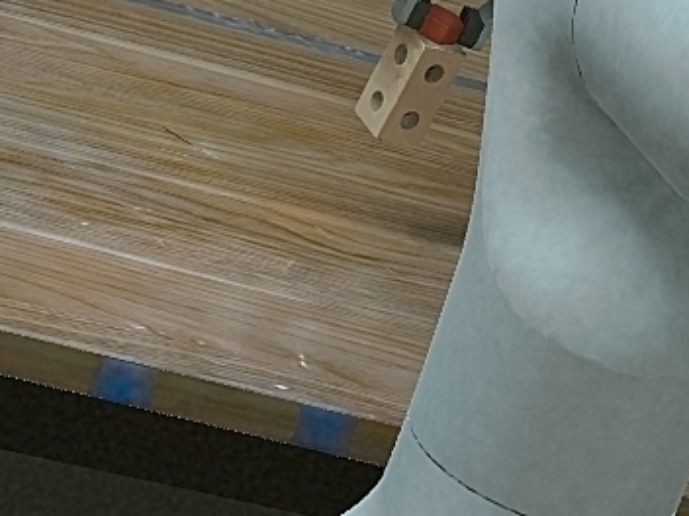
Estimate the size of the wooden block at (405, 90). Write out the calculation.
True span ≈ 6.3 cm
Edges: (380, 140), (431, 41)
Apparent span = √((431 - 380)² + (140 - 41)²) = 111 px
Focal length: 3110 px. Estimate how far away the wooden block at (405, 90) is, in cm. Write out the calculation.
Depth = focal length × true span / apparent span = 3110 × 6.3 / 111 = 176.5 cm
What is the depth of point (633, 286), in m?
1.13
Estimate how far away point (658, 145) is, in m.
1.07
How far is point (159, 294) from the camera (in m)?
1.57
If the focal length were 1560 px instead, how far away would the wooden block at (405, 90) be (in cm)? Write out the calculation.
Depth = focal length × true span / apparent span = 1560 × 6.3 / 111 = 88.5 cm
